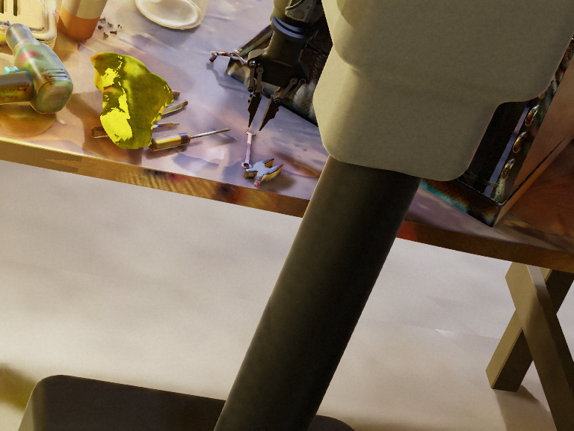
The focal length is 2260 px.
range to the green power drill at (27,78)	322 cm
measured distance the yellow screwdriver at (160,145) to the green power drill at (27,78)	21 cm
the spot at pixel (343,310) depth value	316 cm
